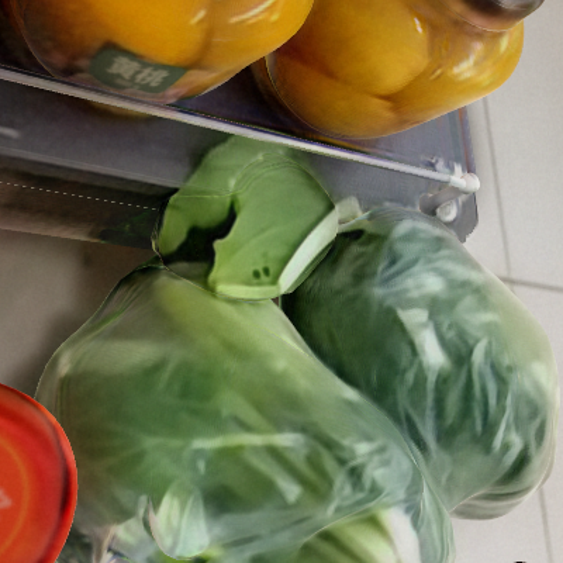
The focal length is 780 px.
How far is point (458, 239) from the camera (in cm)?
48.3
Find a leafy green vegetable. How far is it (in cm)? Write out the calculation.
Position in the image: (241, 245)
Edges: (167, 199), (330, 249)
Span in pixels = √((330 - 167)² + (249 - 199)²) = 170 px
Actual span ≈ 9.4 cm
Depth = focal length × actual span / span in pixels = 780 × 9.4 / 170 = 43.1 cm
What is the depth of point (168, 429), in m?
0.325
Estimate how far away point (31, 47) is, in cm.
34.2
